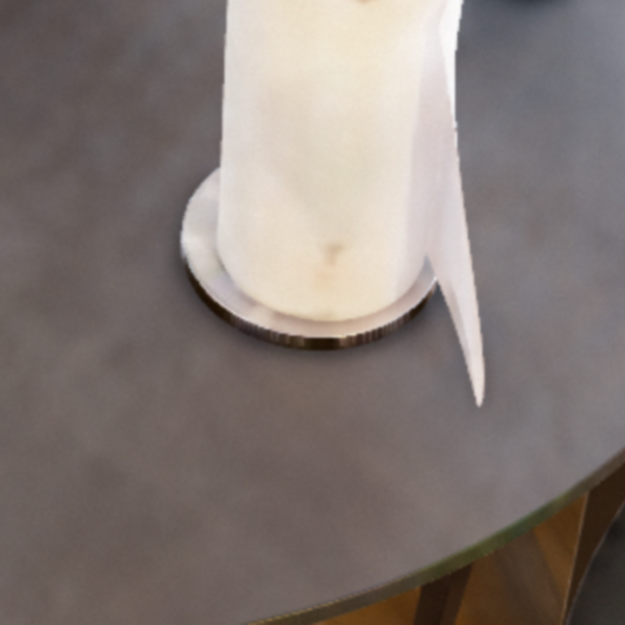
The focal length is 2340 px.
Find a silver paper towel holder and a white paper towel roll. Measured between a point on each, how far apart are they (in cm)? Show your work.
Silver paper towel holder: at (208, 288), depth: about 145.7 cm
White paper towel roll: at (303, 189), depth: about 136.5 cm
Gap across the image: about 9.4 cm
Depth gap = 145.7 - 136.5 = 9.2 cm
Distance = sqrt(gap across the image^2 + depth gap^2) = sqrt(9.4^2 + 9.2^2) = 13.2 cm
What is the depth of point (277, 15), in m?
1.274
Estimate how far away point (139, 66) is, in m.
1.600
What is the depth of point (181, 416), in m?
1.406
